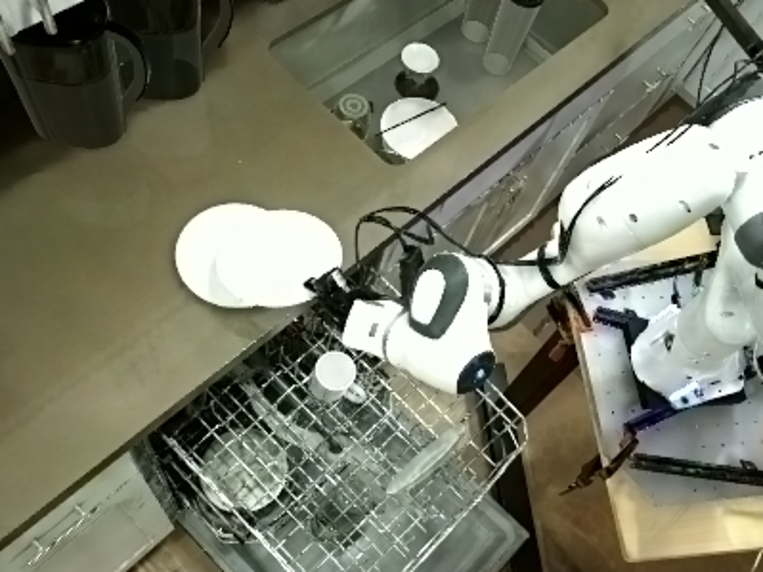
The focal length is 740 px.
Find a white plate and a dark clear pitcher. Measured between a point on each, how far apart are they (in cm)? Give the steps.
White plate: at (274, 240), depth ≈ 122.9 cm
Dark clear pitcher: at (64, 88), depth ≈ 116.4 cm
Gap in the image plane ≈ 39.2 cm
Depth gap = 122.9 − 116.4 = 6.5 cm
Distance = √(gap in the image plane² + depth gap²) = √(39.2² + 6.5²) = 39.7 cm
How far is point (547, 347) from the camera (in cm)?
170.9
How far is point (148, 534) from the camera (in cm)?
167.3
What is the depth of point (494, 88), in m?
1.84
